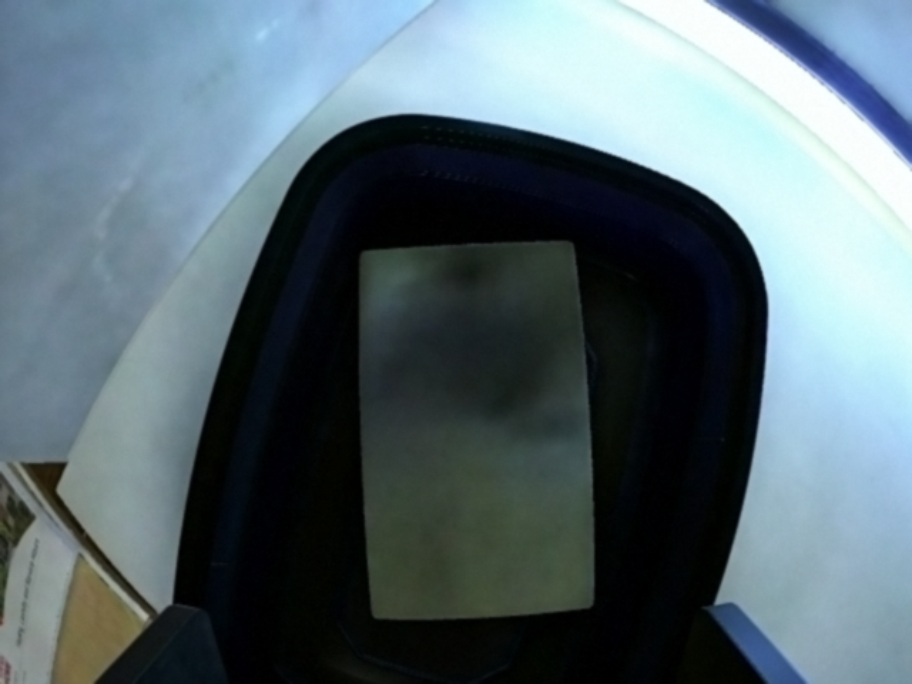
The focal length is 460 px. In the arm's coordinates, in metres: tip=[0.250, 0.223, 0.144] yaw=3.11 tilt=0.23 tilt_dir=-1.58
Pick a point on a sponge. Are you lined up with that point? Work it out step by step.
Sponge: at (428, 339)
Where the gripper would land: (454, 560)
Gap right in the picture ≈ -0.007 m
Gap up in the picture ≈ 0.065 m
Picture right, in the arm's axes = (cos(yaw), sin(yaw)) = (cos(3.11), sin(3.11)) = (-1.000, 0.032)
Picture up, in the arm's axes = (-sin(yaw), cos(yaw)) = (-0.032, -1.000)
Move = gap right × picture right + gap up × picture up = -0.007 × (-1.000, 0.032) + 0.065 × (-0.032, -1.000) = (0.005, -0.065) m
Target = tip + move = (0.250, 0.223) + (0.005, -0.065) = (0.255, 0.158) m
Distance to move = √(0.005² + (-0.065)²) = 0.065 m
Lined up (within 0.02 m)? 0.065 ≥ 0.02, so no
